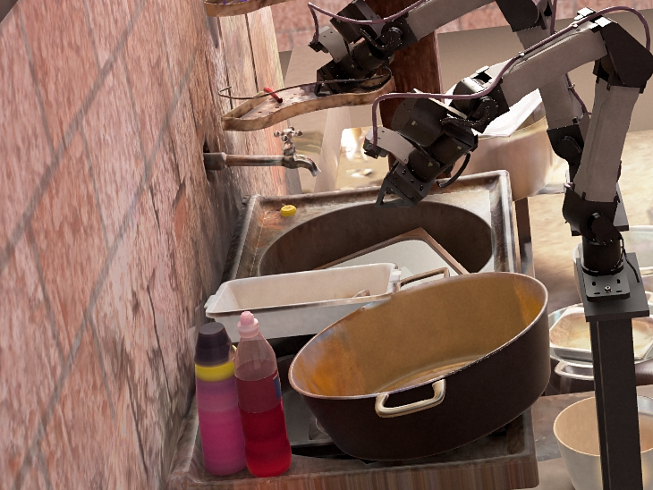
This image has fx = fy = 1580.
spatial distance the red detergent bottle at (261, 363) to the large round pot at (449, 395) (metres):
0.27
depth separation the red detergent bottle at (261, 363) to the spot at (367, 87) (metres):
0.82
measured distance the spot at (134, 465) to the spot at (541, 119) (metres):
2.07
